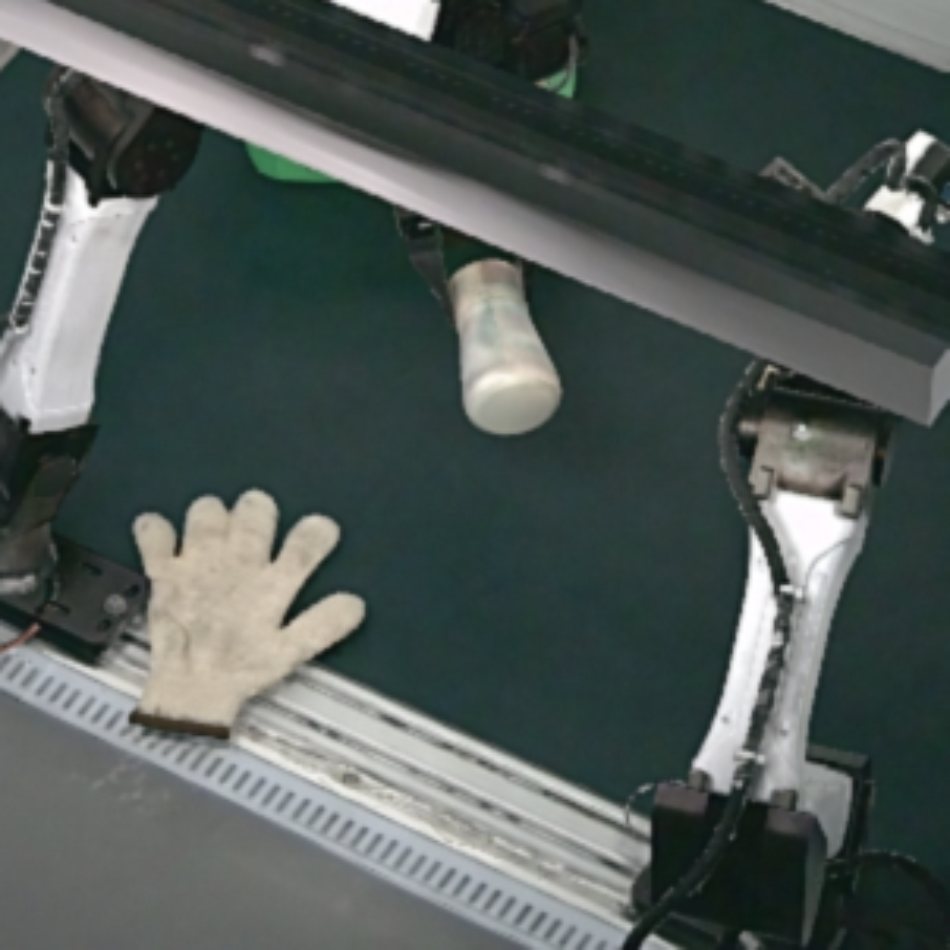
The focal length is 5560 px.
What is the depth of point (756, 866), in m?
3.176
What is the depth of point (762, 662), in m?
3.151
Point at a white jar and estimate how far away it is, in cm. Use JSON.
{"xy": [511, 347], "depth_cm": 372.1}
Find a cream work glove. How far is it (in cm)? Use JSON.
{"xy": [215, 583], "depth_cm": 375.8}
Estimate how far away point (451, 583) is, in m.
3.768
